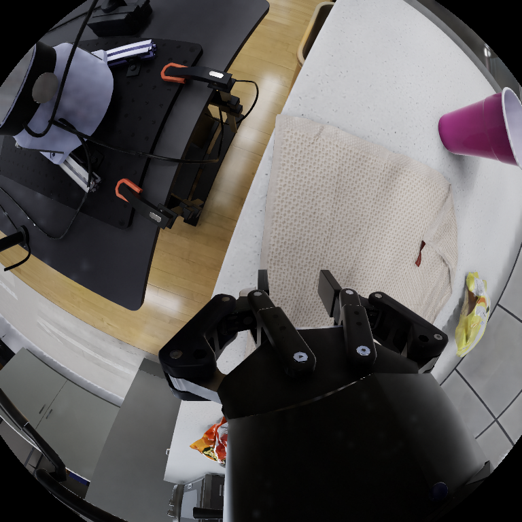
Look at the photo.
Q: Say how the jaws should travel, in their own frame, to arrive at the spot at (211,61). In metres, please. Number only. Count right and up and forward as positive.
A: -0.095, +0.269, +0.142
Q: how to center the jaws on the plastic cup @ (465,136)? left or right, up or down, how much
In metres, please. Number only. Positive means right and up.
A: +0.210, +0.161
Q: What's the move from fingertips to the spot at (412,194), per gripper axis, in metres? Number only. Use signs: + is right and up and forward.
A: +0.159, +0.078, +0.065
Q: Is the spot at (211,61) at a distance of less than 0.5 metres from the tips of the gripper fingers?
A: yes
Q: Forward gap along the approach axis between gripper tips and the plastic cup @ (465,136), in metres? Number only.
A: 0.020
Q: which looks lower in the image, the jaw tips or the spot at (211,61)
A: the jaw tips
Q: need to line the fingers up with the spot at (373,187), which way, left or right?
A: right
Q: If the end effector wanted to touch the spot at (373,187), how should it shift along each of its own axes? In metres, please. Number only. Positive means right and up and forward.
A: +0.098, +0.078, +0.062
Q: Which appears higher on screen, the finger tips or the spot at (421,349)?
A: the finger tips
